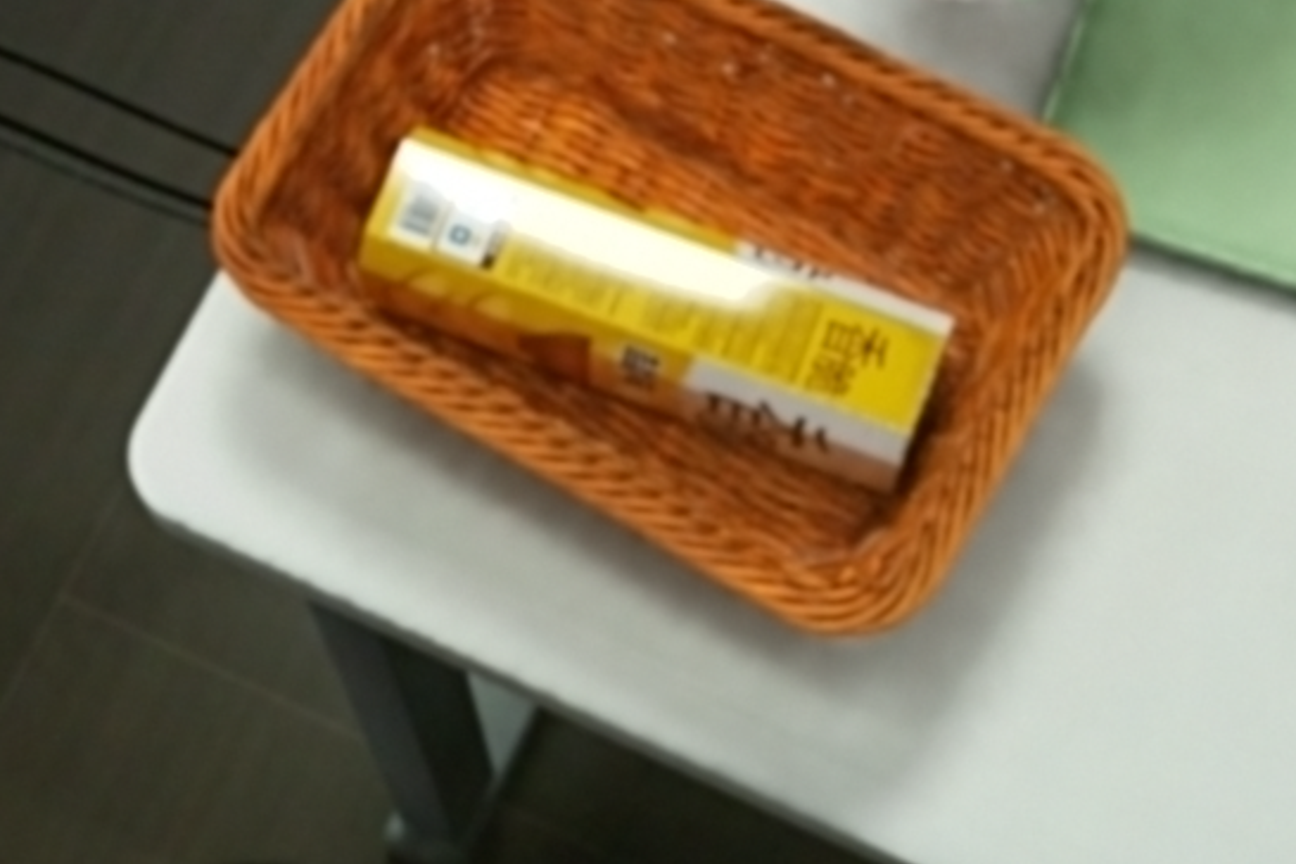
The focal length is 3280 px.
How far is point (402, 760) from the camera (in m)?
1.710
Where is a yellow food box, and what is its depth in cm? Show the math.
Location: (805, 342)
Edge pixels: (377, 206), (922, 407)
Span in pixels = √((922 - 377)² + (407 - 206)²) = 581 px
Actual span ≈ 20.9 cm
Depth = focal length × actual span / span in pixels = 3280 × 20.9 / 581 = 118.0 cm
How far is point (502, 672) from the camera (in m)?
1.207
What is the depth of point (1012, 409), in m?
1.135
